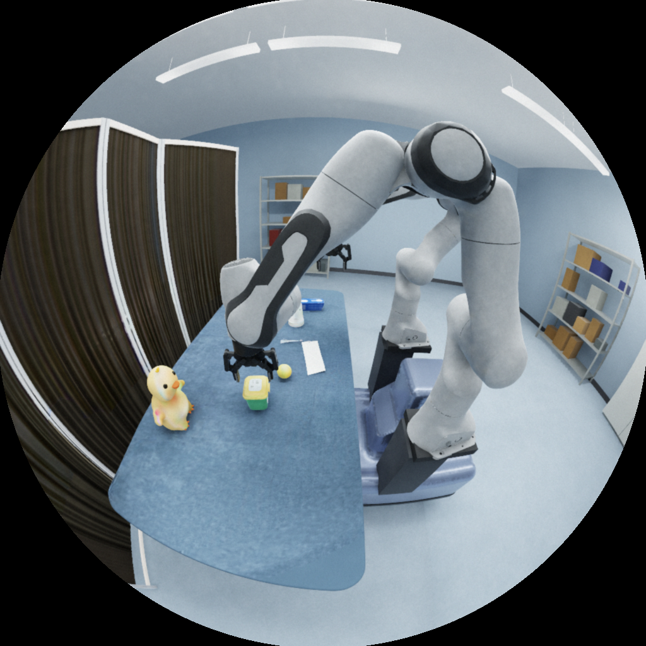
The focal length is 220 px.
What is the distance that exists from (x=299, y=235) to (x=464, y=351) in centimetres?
35.4

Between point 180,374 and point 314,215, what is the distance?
75.5 centimetres

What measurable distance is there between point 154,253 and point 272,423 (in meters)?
1.018

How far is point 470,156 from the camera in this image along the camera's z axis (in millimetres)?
162

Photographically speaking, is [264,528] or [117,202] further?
[117,202]

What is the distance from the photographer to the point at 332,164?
266 mm

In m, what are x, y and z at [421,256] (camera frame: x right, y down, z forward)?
(0.343, -0.231, 0.705)

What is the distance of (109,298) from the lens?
574 millimetres

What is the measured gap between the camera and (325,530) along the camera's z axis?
0.331 m

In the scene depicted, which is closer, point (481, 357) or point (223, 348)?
point (481, 357)

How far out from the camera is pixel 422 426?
1.616ft

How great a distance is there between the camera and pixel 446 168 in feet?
0.602

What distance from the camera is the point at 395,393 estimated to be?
85.8 cm

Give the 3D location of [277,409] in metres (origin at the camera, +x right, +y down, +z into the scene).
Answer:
(-0.135, 0.260, 0.629)

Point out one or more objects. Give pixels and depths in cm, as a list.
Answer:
- white bookmark (312, 355): 86.4 cm
- yellow toy (170, 410): 47.8 cm

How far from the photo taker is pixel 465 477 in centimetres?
69.1

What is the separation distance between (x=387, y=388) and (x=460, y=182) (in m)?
0.881

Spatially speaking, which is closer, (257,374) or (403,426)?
(403,426)
